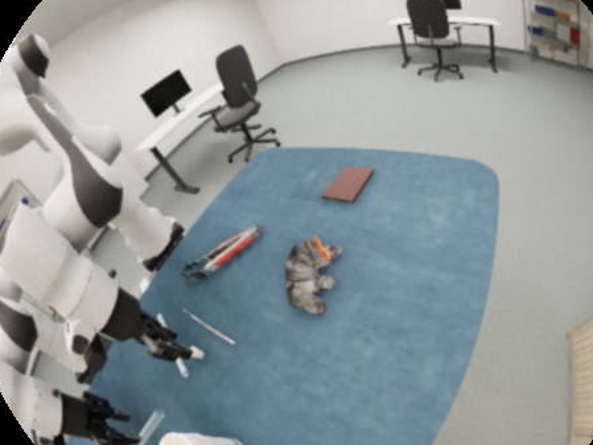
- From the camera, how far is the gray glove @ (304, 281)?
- The depth is 40.1 cm.
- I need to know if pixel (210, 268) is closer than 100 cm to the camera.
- Yes
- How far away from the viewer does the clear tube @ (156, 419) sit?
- About 31.1 cm from the camera.
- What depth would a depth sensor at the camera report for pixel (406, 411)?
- 22.8 cm, roughly.
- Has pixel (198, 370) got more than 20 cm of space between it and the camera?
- Yes
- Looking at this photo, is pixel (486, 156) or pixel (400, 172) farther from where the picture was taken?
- pixel (486, 156)
